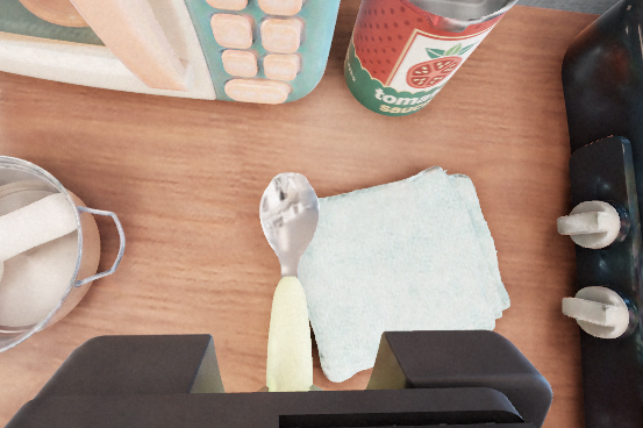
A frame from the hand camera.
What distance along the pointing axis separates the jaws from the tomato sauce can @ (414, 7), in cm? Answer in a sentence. To be level with the tomato sauce can @ (414, 7), the gripper must still advance 4.3 cm.
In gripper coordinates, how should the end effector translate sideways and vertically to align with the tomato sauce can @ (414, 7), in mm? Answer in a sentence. The in-plane displacement from the gripper axis to the tomato sauce can @ (414, 7) amounts to 54 mm to the right and 161 mm up.
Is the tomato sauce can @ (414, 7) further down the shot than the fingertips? No.
